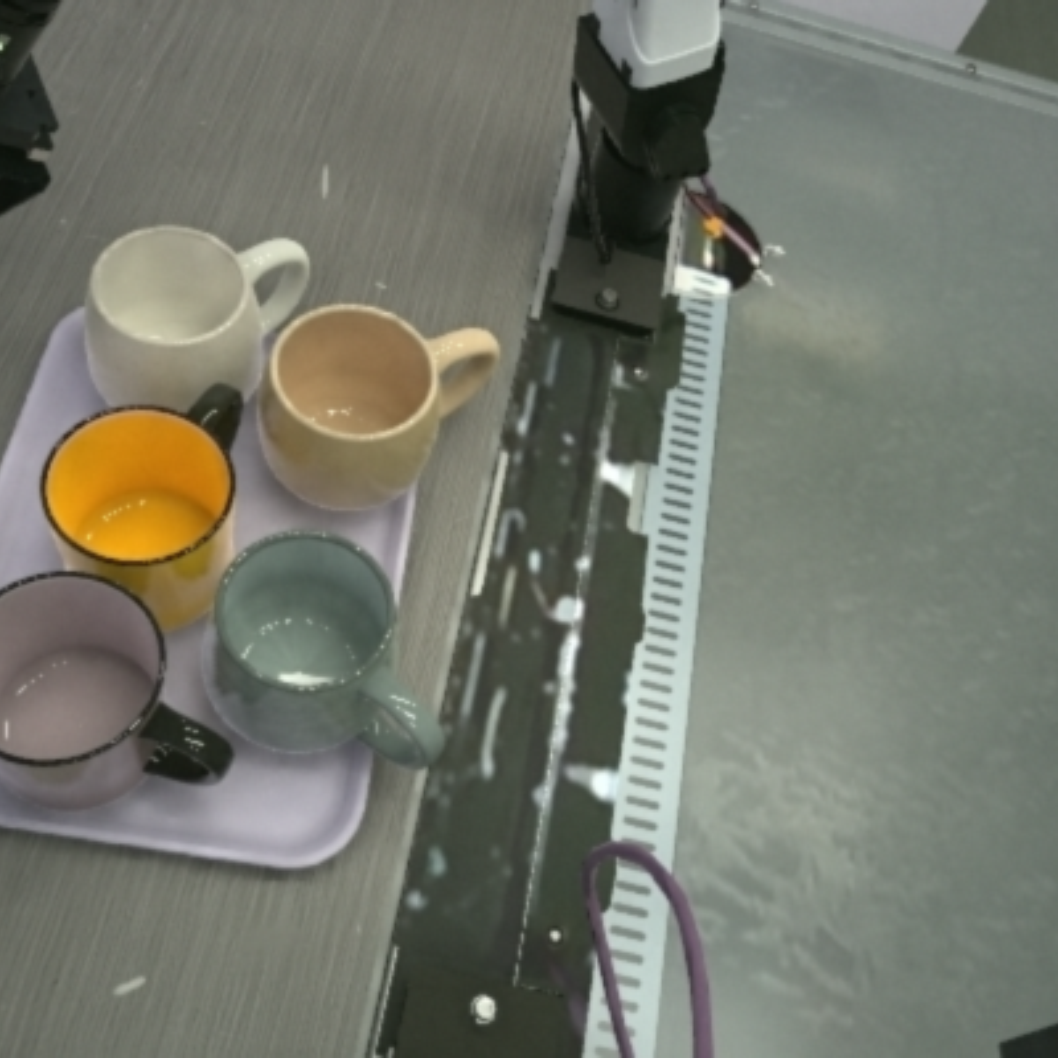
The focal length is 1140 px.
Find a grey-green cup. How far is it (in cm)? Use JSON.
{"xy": [273, 633], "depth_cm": 58.6}
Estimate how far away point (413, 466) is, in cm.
59.7
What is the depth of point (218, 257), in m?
0.614
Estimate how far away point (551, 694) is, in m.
0.609
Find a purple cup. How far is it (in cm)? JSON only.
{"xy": [83, 686], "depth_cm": 55.5}
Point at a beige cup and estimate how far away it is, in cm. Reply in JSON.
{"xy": [384, 395], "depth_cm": 65.5}
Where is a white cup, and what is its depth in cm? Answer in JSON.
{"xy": [152, 302], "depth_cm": 65.3}
